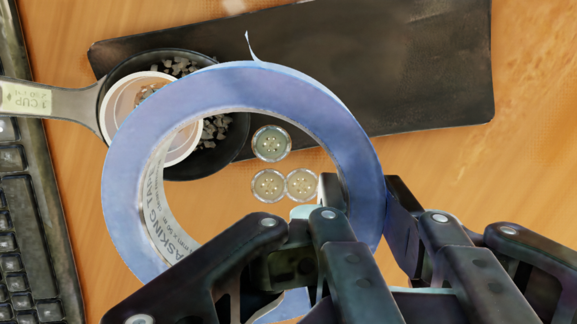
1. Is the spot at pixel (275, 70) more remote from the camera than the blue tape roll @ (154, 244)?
No.
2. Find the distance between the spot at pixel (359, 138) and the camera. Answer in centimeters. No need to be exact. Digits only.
14
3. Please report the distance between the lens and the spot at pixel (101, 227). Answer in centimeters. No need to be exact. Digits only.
33
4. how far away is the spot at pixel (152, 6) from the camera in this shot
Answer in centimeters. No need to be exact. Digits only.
27
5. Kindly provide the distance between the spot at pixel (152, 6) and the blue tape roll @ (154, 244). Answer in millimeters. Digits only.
190
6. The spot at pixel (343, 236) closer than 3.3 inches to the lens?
No.
